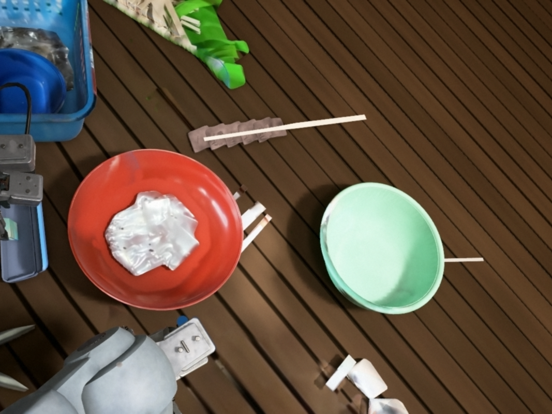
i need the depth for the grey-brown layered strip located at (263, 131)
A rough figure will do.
114 centimetres
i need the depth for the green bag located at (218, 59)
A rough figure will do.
116 centimetres
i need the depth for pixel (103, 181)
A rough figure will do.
92 centimetres
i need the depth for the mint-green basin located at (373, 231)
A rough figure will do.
114 centimetres
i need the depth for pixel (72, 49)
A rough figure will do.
107 centimetres
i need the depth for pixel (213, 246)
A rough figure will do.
98 centimetres
